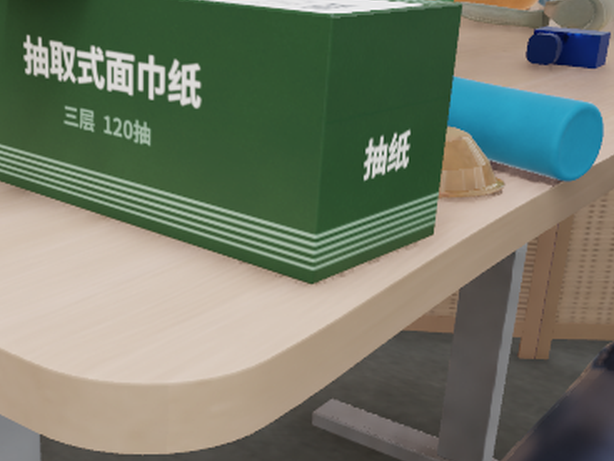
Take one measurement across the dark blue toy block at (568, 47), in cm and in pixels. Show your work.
True size: about 7.8 cm
Endpoints: (527, 44), (607, 50)
Size in pixels = sqrt((607 - 527)^2 + (50 - 44)^2) = 80 px
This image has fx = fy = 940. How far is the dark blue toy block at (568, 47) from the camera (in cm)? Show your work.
Distance from the camera = focal length * true size / size in pixels = 940 * 7.8 / 80 = 91.7 cm
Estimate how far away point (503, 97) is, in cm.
52.4
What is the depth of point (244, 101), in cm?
35.8
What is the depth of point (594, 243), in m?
1.94
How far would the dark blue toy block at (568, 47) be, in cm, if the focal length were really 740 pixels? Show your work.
Distance from the camera = focal length * true size / size in pixels = 740 * 7.8 / 80 = 72.2 cm
